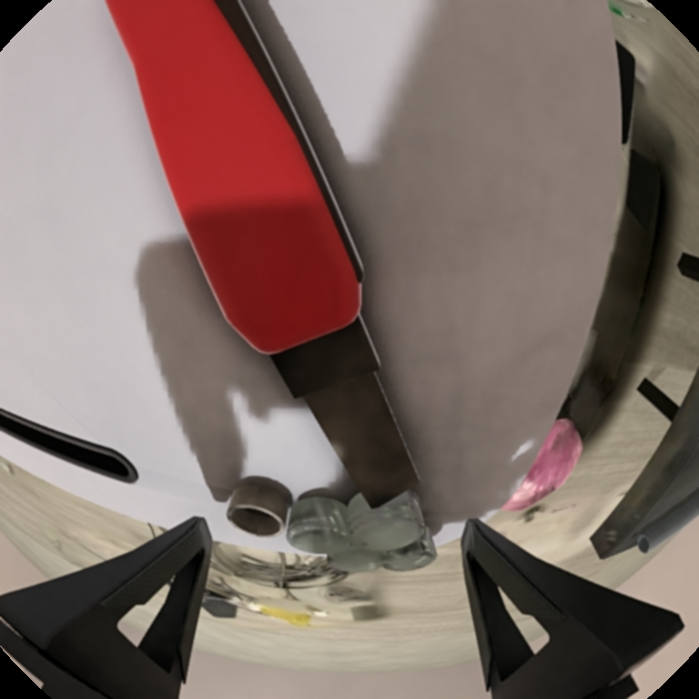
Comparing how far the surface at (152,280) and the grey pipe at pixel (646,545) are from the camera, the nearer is the surface at (152,280).
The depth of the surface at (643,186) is 10.0 inches.
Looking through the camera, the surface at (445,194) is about 2.4 inches away.
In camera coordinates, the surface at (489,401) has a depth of 3.4 inches.
